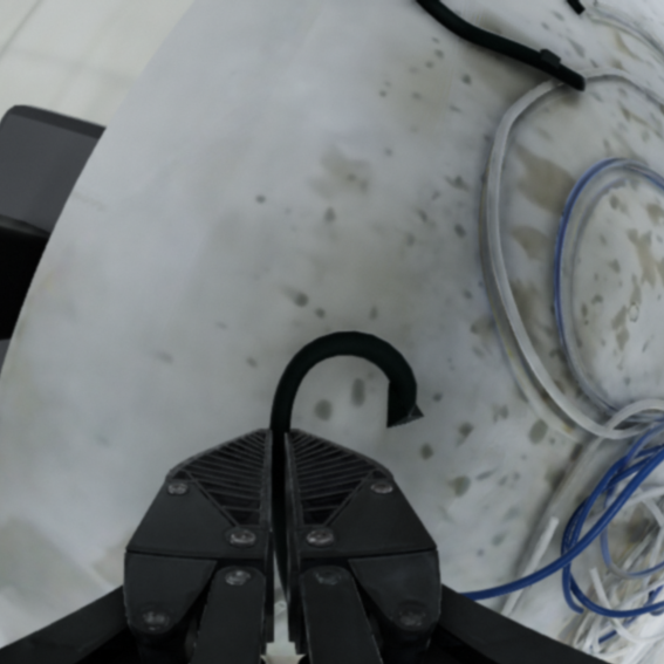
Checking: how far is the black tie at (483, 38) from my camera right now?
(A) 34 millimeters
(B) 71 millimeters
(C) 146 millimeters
C
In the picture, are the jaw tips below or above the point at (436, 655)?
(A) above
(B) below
A
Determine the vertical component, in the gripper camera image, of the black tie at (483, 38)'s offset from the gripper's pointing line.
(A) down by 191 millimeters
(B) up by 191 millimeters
B
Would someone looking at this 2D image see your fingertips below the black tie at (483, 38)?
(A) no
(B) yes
B
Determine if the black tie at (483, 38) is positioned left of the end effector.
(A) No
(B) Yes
A
